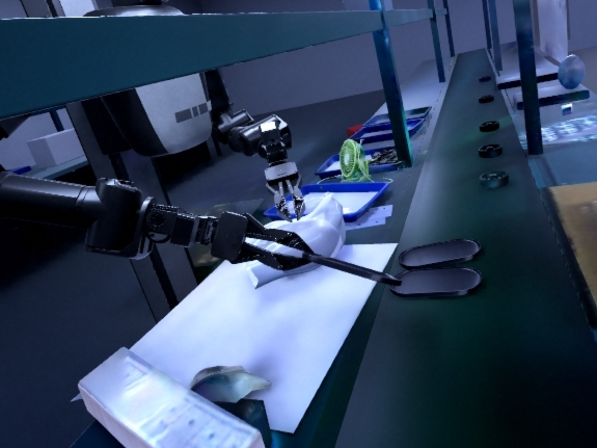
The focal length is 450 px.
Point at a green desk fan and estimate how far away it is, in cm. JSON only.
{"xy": [349, 150], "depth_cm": 154.3}
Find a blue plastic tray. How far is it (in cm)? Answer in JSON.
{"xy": [313, 187], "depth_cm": 158.3}
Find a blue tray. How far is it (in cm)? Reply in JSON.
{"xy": [336, 173], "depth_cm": 171.3}
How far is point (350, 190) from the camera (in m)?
1.508
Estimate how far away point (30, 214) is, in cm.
74.4
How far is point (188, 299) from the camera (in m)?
1.078
